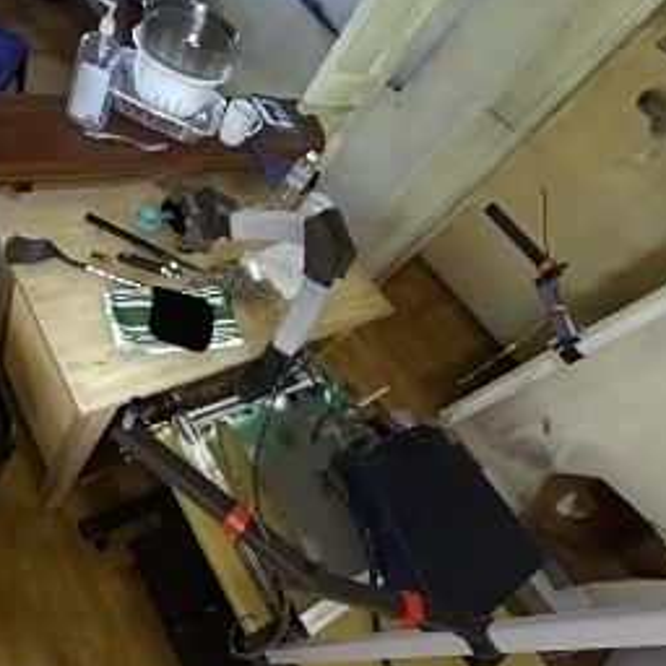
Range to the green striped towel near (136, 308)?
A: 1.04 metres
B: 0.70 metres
A

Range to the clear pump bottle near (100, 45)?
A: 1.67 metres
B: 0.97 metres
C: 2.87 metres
B

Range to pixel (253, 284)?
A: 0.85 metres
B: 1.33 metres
B

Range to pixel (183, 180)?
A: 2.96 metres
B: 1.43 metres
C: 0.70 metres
B

